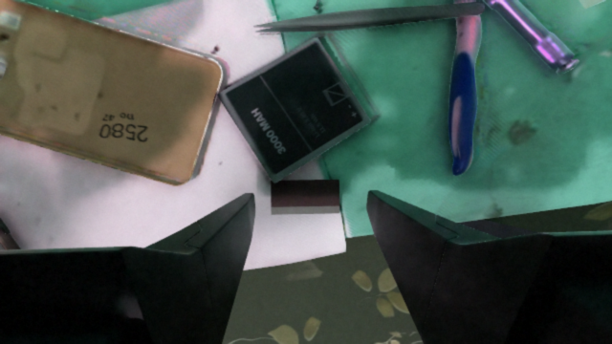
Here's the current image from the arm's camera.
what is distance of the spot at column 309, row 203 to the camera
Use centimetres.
The spot at column 309, row 203 sits 14.8 cm from the camera.
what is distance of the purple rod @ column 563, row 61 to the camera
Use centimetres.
The purple rod @ column 563, row 61 sits 14.8 cm from the camera.
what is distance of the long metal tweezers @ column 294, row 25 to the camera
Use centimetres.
The long metal tweezers @ column 294, row 25 sits 14.3 cm from the camera.
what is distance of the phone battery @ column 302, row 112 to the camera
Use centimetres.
The phone battery @ column 302, row 112 sits 14.5 cm from the camera.
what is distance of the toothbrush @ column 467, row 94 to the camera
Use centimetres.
The toothbrush @ column 467, row 94 sits 14.6 cm from the camera.
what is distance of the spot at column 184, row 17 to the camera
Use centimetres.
The spot at column 184, row 17 sits 14.9 cm from the camera.
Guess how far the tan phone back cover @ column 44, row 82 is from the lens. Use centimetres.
The z-distance from the camera to the tan phone back cover @ column 44, row 82 is 14.5 cm.
